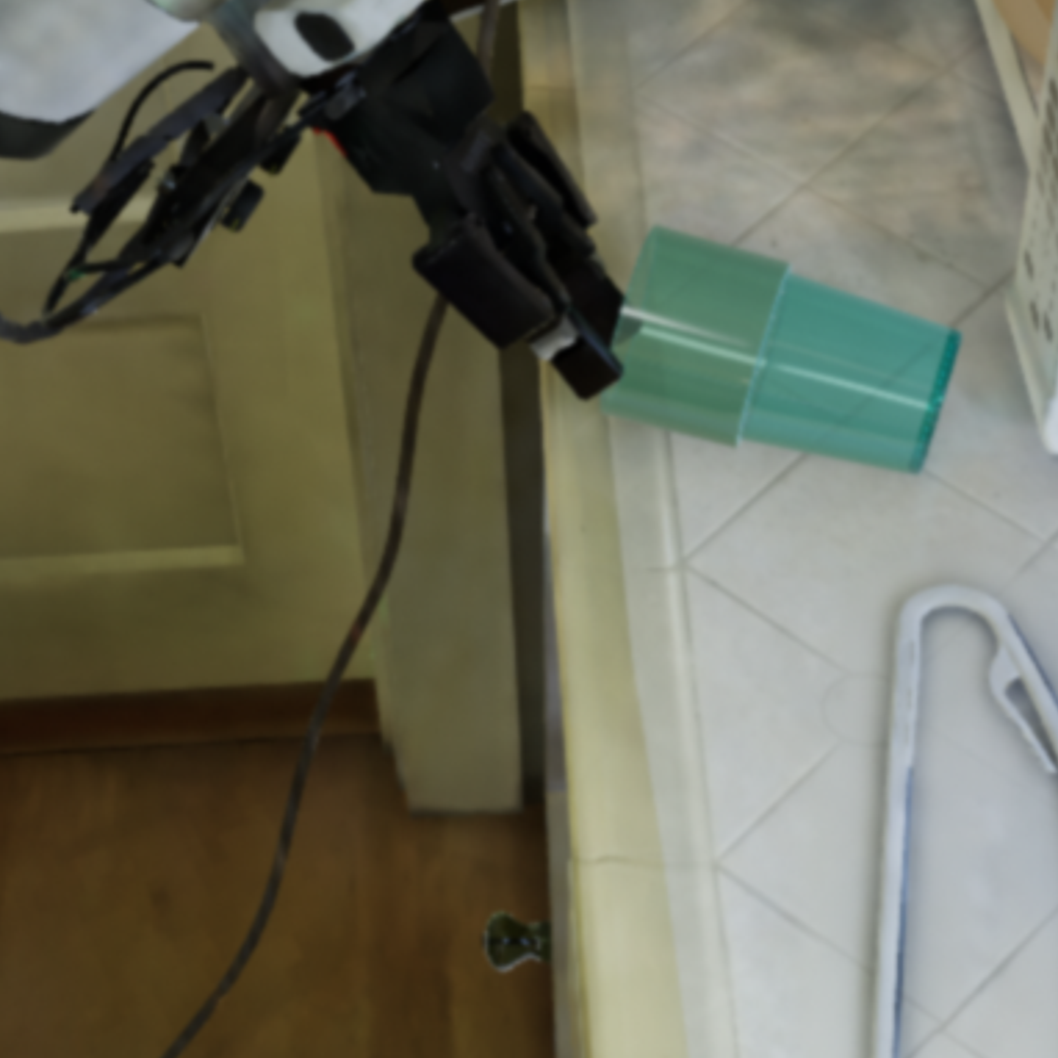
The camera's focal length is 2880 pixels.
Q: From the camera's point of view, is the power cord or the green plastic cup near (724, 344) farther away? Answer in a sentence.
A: The power cord, it's more distant.
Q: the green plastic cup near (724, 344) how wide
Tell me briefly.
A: Around 0.07 m, I'd say.
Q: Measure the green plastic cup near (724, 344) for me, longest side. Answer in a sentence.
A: My estimate is 0.14 m.
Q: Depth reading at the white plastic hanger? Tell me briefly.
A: Around 1.19 m.
